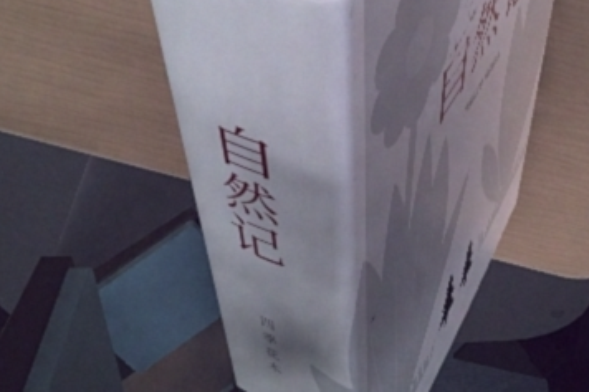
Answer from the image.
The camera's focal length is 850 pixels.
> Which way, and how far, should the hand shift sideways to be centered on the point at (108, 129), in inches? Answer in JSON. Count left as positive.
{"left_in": 4.4}
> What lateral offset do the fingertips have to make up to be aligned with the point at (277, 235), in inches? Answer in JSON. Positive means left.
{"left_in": 0.8}
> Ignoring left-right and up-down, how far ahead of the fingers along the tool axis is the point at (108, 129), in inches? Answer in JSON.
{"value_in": 8.1}
